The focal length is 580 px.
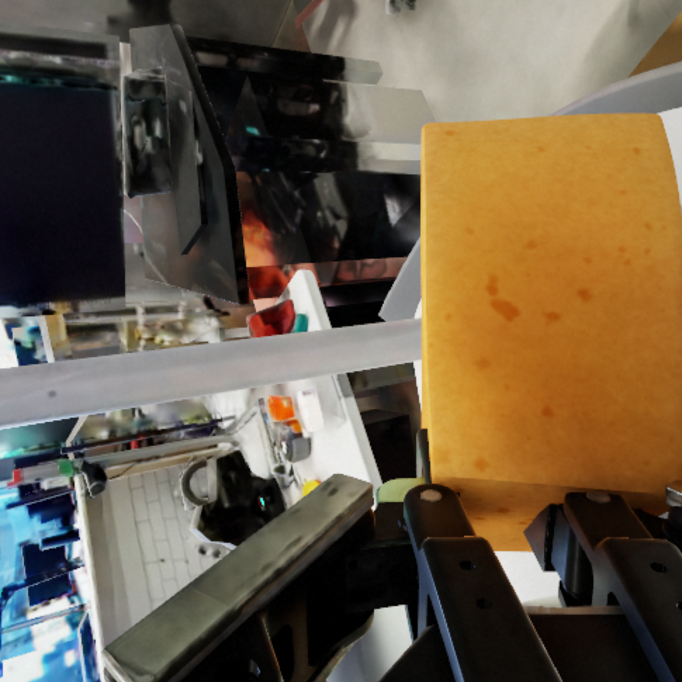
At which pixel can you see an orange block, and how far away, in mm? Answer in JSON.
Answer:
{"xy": [587, 310], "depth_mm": 127}

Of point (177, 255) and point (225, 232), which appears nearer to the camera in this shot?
point (225, 232)

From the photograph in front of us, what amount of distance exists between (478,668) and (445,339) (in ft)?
0.233

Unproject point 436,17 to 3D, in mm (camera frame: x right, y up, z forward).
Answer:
(269, 909, 1635)

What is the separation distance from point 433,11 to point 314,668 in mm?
1847

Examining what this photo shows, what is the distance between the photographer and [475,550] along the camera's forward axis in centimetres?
9.4

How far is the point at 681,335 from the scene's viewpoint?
0.123m

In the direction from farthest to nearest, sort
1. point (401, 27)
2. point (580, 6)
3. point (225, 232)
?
point (401, 27)
point (580, 6)
point (225, 232)

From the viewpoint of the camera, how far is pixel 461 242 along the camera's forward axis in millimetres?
133

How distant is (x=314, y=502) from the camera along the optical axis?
0.365 feet

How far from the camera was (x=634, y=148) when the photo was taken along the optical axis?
0.137 meters

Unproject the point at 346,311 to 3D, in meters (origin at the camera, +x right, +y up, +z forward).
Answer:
(0.011, 0.058, 1.136)

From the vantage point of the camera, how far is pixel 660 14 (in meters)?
1.090

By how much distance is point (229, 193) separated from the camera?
1111 mm

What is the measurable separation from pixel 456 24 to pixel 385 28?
13.88 inches

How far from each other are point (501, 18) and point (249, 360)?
57.75 inches

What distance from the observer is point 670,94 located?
0.330 m
